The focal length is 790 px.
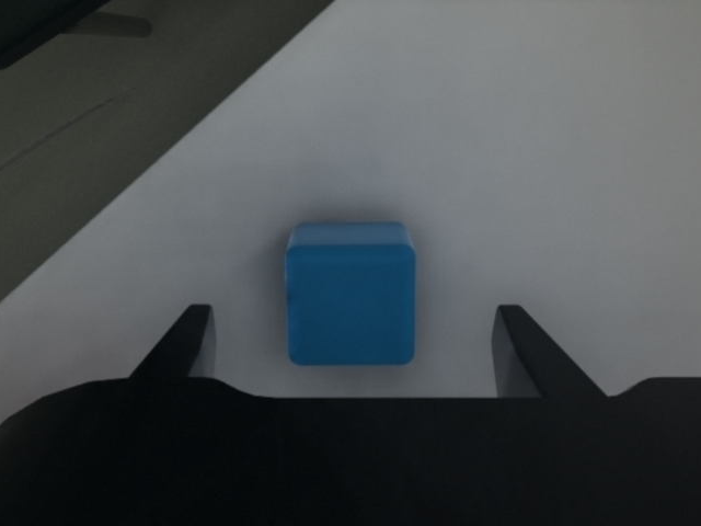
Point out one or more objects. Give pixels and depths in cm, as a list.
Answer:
- blue toy block (367, 278): 15.6 cm

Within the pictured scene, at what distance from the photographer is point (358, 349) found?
0.160 m

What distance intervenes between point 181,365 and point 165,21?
2.694 ft

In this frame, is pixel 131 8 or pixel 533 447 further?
pixel 131 8

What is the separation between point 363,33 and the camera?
0.556ft

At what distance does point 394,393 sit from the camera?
0.192 meters

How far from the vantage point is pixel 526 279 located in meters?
0.184

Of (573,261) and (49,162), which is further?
(49,162)

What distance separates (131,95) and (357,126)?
0.781 meters

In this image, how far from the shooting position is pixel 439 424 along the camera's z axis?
0.108ft

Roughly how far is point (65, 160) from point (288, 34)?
0.301 meters

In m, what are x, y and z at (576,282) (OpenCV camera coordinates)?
(0.053, 0.004, 0.185)

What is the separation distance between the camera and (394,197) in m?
0.179

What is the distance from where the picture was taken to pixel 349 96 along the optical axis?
0.173 m

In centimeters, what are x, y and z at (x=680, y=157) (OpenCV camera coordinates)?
(7.4, -2.4, 17.7)

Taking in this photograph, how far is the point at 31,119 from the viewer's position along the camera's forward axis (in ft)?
2.959

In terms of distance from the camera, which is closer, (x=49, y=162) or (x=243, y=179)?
(x=243, y=179)

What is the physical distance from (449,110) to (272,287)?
57 millimetres
